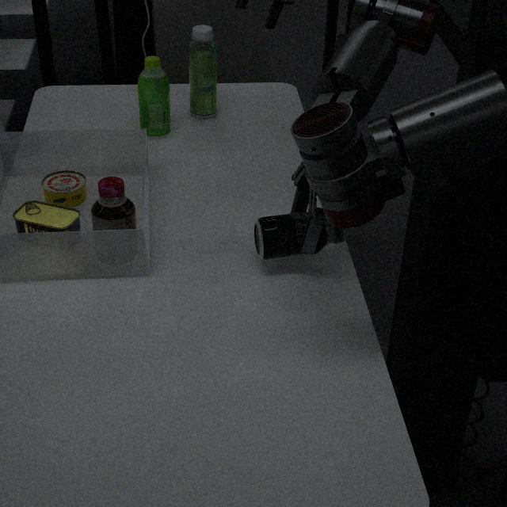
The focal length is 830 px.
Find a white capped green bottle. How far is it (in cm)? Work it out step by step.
Position in the image: (206, 101)
Opposite edges: (203, 38), (203, 118)
Size in pixels = 118 − 38 = 80 px
Physical size ≈ 16.5 cm
Distance from the camera = focal length × physical size ÷ size in pixels = 830 × 16.5 ÷ 80 = 171.2 cm
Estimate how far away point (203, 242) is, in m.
1.347
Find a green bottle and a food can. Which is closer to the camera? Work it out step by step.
Green bottle: pixel (151, 85), depth ≈ 158.3 cm
Food can: pixel (70, 193), depth ≈ 140.2 cm
Compare the depths: 140.2 < 158.3
Closer: food can
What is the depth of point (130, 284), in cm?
125.0
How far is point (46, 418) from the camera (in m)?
1.024
